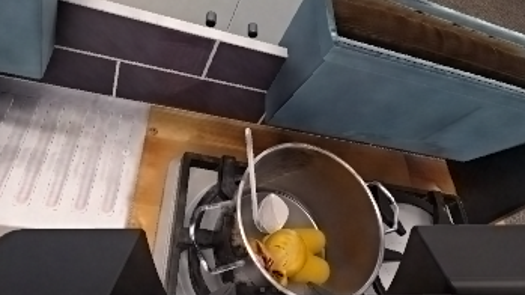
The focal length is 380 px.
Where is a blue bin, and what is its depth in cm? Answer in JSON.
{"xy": [346, 88], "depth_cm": 24.8}
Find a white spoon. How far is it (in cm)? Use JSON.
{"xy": [268, 209], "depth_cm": 27.0}
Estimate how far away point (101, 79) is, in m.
0.304
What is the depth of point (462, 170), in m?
0.405
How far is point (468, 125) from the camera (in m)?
0.297
